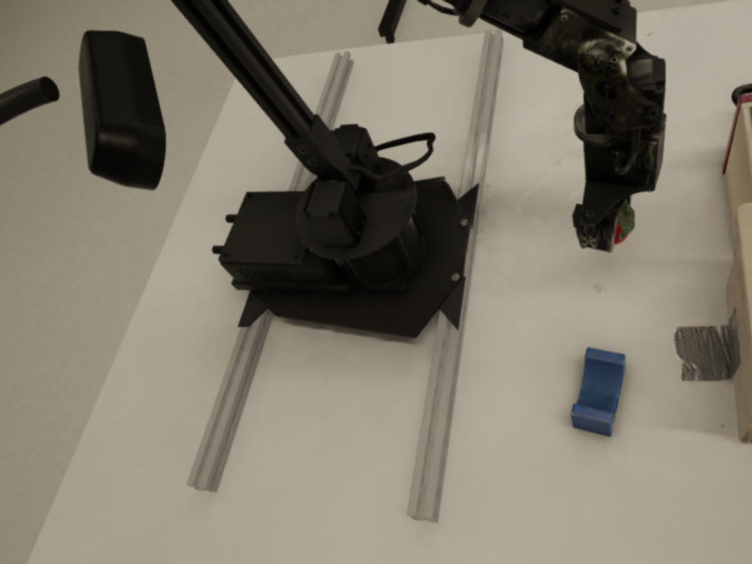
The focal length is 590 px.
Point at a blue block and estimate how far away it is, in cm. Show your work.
Position in the image: (600, 421)
Endpoints: (589, 431), (606, 350)
Span in pixels = √((606 − 589)² + (431 − 350)²) = 83 px
Actual span ≈ 6.4 cm
Depth = focal length × actual span / span in pixels = 590 × 6.4 / 83 = 45.5 cm
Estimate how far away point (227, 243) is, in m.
0.589
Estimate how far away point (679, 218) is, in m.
0.546
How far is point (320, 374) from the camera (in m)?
0.570
